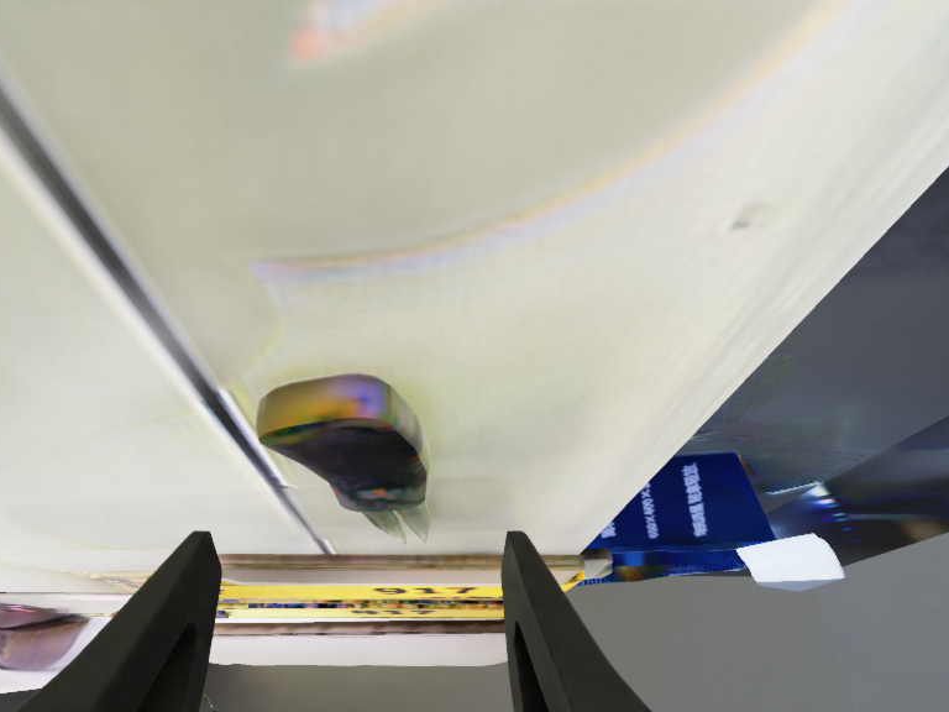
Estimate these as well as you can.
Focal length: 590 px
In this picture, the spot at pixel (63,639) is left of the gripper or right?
left
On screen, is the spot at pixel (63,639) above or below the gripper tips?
Below.
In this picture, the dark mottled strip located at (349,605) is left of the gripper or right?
left
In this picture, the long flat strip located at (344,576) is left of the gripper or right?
left
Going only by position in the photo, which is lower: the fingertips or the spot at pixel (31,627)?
The spot at pixel (31,627).
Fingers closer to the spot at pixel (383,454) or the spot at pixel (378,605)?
spot at pixel (383,454)
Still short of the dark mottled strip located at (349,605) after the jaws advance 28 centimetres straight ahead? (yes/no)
No.
